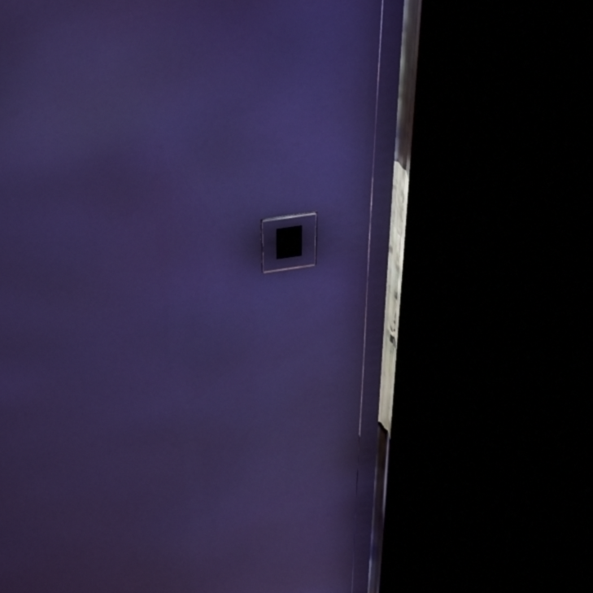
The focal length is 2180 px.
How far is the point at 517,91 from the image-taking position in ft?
9.194

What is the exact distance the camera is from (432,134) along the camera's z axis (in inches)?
111.87

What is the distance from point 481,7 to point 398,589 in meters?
1.490

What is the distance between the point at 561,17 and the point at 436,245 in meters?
0.458

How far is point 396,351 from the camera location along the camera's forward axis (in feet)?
10.666

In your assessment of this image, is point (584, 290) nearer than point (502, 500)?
Yes

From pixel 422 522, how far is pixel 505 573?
11.22 inches

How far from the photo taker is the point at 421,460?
3516 millimetres

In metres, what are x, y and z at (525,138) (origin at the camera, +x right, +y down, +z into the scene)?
(0.304, -0.209, 2.885)

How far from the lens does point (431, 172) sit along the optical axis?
2907 mm

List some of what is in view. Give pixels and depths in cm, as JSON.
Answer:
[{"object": "framed black rectangle", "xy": [290, 248], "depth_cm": 307.4}]

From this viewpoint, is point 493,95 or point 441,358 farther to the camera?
point 441,358

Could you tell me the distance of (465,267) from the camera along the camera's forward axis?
10.167ft

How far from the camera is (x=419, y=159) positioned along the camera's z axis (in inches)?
113.31

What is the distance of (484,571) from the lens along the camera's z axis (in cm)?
387.1

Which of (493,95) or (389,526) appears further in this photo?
(389,526)

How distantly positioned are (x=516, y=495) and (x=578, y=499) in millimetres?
124

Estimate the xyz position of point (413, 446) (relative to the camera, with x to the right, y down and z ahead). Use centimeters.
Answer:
(18.7, 24.0, 347.6)
